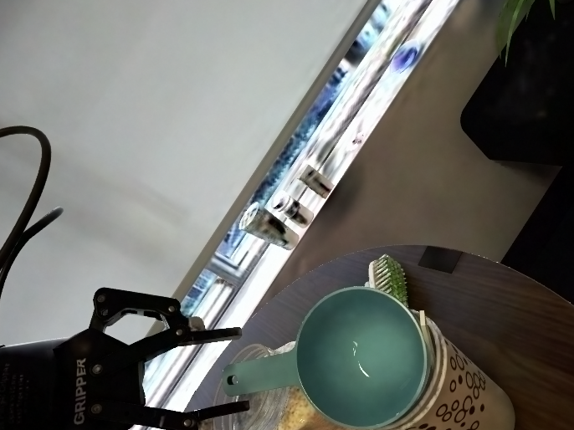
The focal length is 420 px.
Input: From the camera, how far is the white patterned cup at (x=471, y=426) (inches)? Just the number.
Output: 11.2
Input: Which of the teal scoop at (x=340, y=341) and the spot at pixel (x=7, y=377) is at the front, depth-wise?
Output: spot at pixel (x=7, y=377)
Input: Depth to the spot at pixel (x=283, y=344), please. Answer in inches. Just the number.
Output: 24.2
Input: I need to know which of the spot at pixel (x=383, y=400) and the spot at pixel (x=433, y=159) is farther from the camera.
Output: spot at pixel (x=433, y=159)
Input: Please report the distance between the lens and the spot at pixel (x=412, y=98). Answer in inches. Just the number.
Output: 48.3
